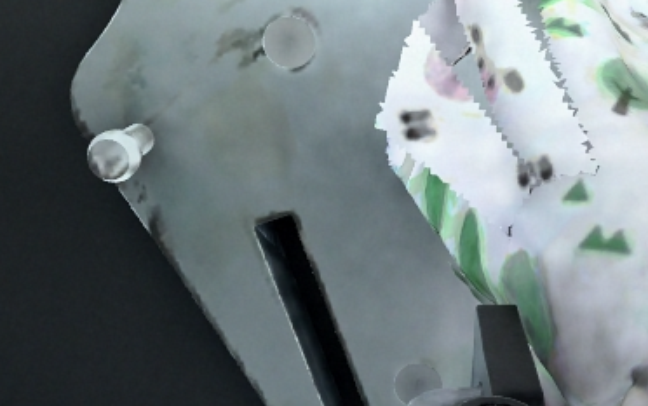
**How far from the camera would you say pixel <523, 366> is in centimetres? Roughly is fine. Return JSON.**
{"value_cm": 14}

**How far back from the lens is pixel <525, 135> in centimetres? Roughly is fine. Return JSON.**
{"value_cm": 16}

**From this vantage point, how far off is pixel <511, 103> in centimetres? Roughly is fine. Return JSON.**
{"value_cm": 16}

